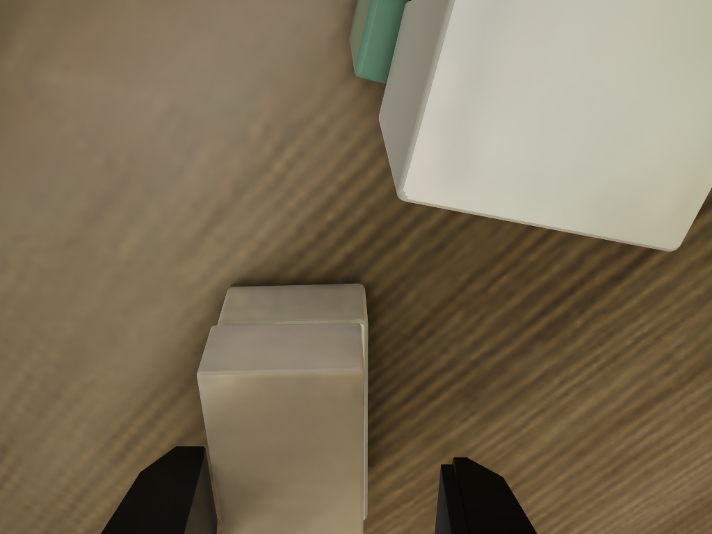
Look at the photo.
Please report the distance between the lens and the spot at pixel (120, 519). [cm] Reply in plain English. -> The camera sees the spot at pixel (120, 519) at a depth of 10.1 cm.
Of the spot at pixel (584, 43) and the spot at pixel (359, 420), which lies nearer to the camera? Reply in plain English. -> Between the spot at pixel (359, 420) and the spot at pixel (584, 43), the nearer to the camera turns out to be the spot at pixel (584, 43).
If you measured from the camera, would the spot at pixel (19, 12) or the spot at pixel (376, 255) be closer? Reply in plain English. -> Between the spot at pixel (19, 12) and the spot at pixel (376, 255), the lens is nearest to the spot at pixel (19, 12).
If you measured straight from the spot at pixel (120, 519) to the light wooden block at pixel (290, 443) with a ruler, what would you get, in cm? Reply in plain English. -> Measured in 3D, the distance from the spot at pixel (120, 519) to the light wooden block at pixel (290, 443) is 3.1 cm.
